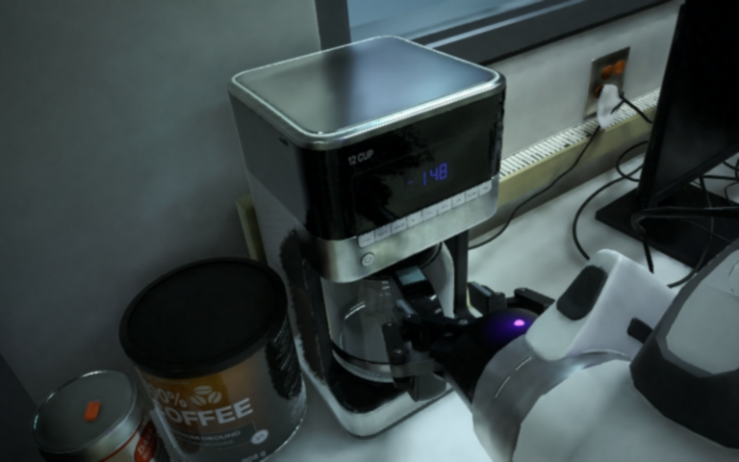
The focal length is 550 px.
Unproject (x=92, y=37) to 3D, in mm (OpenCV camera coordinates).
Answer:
(-251, -176, 495)

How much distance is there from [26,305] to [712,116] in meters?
0.947

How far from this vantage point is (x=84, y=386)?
50.7 cm

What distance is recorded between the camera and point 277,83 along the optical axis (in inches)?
19.47

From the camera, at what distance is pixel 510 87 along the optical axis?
1.002 metres

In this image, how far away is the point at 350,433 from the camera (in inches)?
23.57

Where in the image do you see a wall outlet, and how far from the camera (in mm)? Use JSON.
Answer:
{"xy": [604, 65], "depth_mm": 1129}

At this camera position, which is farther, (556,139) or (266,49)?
(556,139)

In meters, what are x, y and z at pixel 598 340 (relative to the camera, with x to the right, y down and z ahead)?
(0.110, 0.053, 0.263)

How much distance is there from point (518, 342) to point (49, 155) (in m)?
0.466

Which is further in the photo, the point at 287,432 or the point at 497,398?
the point at 287,432

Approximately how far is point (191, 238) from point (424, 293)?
0.303m

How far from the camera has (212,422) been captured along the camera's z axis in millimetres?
533

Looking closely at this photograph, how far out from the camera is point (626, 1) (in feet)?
3.437

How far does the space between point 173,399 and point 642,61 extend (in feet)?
3.852

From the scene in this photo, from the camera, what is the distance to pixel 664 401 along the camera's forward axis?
0.201 meters

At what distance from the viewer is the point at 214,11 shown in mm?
544

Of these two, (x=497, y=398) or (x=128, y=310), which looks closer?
(x=497, y=398)
